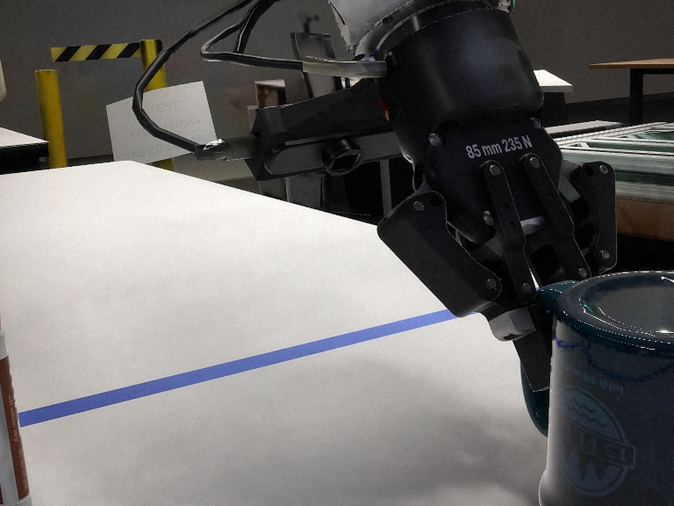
### Estimate the true distance between the surface at (321, 365) and the surface at (10, 268).
A) 152.4cm B) 103.0cm C) 47.0cm D) 69.6cm
C)

### Could you estimate how far the surface at (321, 365) is from the camera?
A) 18.6cm B) 32.9cm C) 58.3cm D) 103.4cm
C)

### Is the surface at (10, 268) nearer than 48cm to the camera or not?
A) Yes B) No
B)

### I need the actual distance from the surface at (263, 363) to the surface at (379, 226), not the on-screen one.
A) 21.6cm B) 44.4cm
A)

### I need the actual distance from the surface at (340, 223) to the surface at (515, 250), not the on-screen one.
A) 41.0cm B) 63.9cm
B)

### The surface at (271, 130) is how far from the camera?
A) 46.8cm B) 89.0cm C) 12.9cm D) 24.6cm
A)

### Tell me how far into the scene the surface at (263, 363) sits, measured from the camera.
A) 59.5cm B) 22.4cm C) 36.5cm
A)

